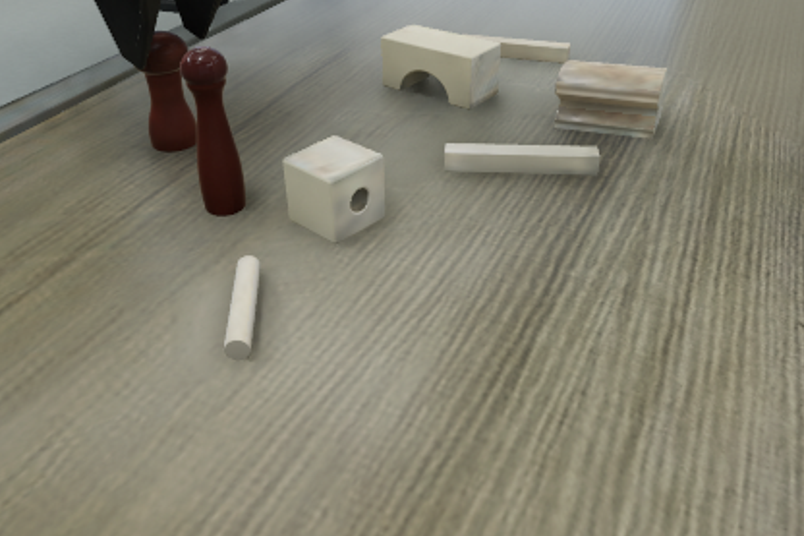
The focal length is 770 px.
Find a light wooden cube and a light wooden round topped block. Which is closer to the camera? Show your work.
Light wooden cube: at (352, 180), depth ≈ 29.9 cm
Light wooden round topped block: at (611, 101), depth ≈ 37.8 cm
Comparison: 29.9 < 37.8
Closer: light wooden cube
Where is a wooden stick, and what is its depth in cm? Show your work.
Position in the image: (468, 163)
Opposite edges: (444, 157), (598, 161)
Apparent span = √((598 - 444)² + (161 - 157)²) = 154 px
Actual span ≈ 6.8 cm
Depth = focal length × actual span / apparent span = 770 × 6.8 / 154 = 34.0 cm
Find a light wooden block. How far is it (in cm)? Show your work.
Position in the image: (476, 68)
Opposite edges: (381, 54), (498, 79)
Apparent span = √((498 - 381)² + (79 - 54)²) = 120 px
Actual span ≈ 6.8 cm
Depth = focal length × actual span / apparent span = 770 × 6.8 / 120 = 43.6 cm
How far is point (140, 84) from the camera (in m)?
0.470
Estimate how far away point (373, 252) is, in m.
0.300
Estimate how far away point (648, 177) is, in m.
0.343
